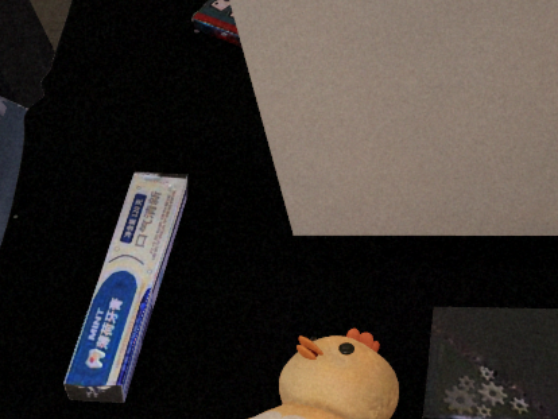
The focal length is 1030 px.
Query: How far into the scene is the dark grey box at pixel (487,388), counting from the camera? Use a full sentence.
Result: The depth of the dark grey box at pixel (487,388) is 79.7 centimetres.
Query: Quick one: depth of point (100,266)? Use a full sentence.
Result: The distance between the camera and point (100,266) comes out to 103.1 centimetres.
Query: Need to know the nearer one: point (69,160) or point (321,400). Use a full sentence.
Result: From the camera's viewpoint, the closer of point (69,160) and point (321,400) is point (321,400).
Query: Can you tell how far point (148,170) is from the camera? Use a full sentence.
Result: The distance from the camera to point (148,170) is 109.2 centimetres.
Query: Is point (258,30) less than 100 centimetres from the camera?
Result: yep
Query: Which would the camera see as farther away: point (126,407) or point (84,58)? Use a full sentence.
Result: Seen from the camera, of point (126,407) and point (84,58) the further one is point (84,58).
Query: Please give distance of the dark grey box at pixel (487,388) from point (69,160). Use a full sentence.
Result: In the real scene, the dark grey box at pixel (487,388) and point (69,160) are separated by 54.0 centimetres, point to point.
